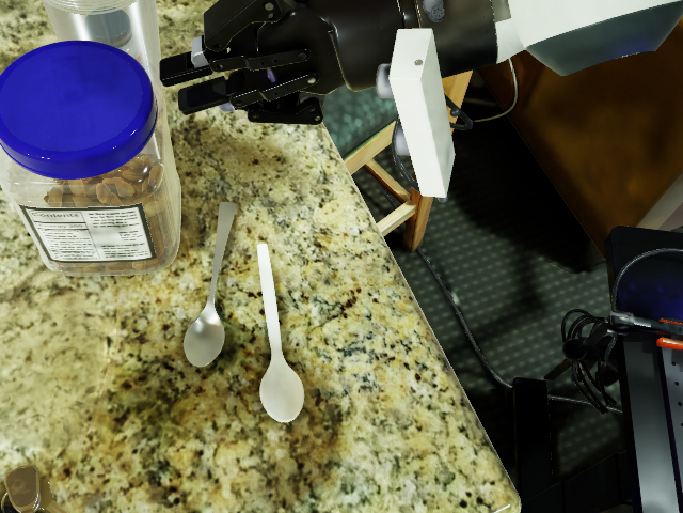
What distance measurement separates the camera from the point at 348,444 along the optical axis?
0.586m

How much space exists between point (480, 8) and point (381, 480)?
36.0 cm

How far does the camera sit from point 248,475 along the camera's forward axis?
1.862 ft

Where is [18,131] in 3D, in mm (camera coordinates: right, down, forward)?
(-222, -86, 497)

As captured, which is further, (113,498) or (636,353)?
(636,353)

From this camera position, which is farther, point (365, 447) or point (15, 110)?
point (365, 447)

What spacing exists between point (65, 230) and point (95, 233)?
0.022 meters

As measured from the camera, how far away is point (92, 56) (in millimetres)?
536

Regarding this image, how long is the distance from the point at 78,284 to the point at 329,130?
0.619m

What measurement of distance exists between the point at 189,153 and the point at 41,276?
182 millimetres

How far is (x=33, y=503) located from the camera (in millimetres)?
537

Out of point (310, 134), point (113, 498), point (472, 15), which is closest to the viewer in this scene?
point (472, 15)

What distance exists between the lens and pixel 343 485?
1.870 feet

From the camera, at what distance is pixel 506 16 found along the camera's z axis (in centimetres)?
45.4

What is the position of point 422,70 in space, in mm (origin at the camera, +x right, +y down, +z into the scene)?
(45, -104, 404)

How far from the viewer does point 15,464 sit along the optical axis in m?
0.556

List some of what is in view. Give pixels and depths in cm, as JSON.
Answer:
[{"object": "metal spoon", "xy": [203, 330], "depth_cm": 62.0}, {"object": "white spoon", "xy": [285, 384], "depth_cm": 60.4}]

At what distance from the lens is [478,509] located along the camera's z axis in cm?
57.0
